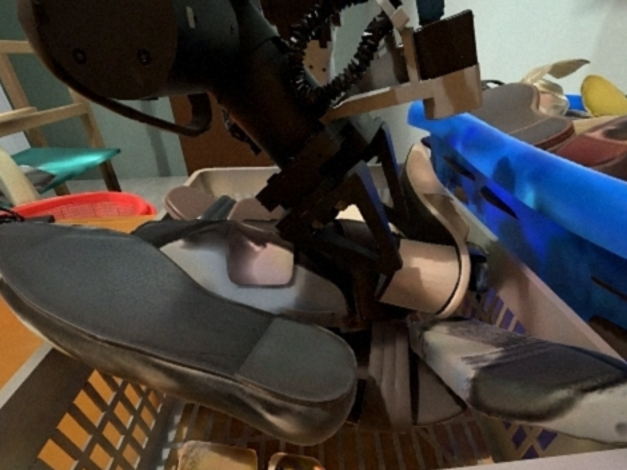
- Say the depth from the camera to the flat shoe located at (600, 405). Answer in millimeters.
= 124
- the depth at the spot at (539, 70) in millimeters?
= 472
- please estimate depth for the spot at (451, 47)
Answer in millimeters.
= 169
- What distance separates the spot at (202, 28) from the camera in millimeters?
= 148
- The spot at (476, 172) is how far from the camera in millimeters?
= 353
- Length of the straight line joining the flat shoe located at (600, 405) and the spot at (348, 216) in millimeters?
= 340
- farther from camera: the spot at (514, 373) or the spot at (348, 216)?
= spot at (348, 216)
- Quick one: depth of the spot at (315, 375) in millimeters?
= 173
